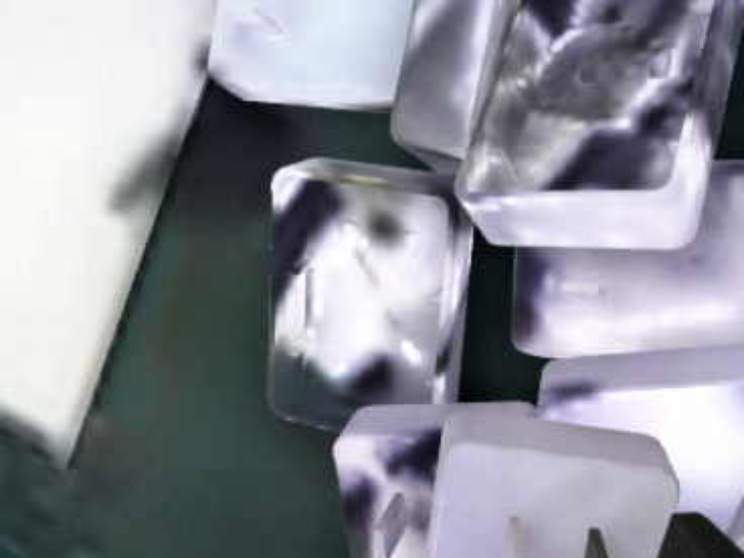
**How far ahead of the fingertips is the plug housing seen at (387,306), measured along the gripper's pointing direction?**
8.4 cm

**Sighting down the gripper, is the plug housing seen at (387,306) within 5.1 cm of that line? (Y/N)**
Y

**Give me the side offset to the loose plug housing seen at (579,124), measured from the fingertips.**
right 5.2 cm

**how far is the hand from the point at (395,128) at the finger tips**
8.5 cm

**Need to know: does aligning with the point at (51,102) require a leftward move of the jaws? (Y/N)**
Y

